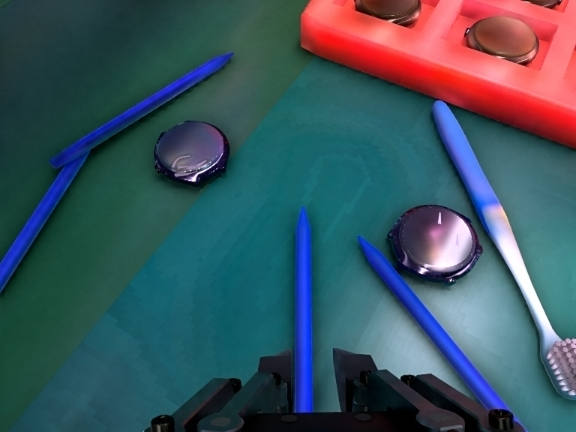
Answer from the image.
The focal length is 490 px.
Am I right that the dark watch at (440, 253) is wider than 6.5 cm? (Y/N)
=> N
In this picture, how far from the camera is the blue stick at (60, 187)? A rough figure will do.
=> 30 cm
